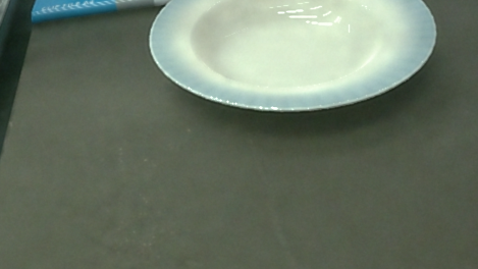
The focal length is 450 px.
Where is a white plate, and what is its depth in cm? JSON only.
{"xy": [228, 56], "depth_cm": 38.3}
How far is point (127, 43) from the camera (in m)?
0.44
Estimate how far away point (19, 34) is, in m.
0.50
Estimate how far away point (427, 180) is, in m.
0.27
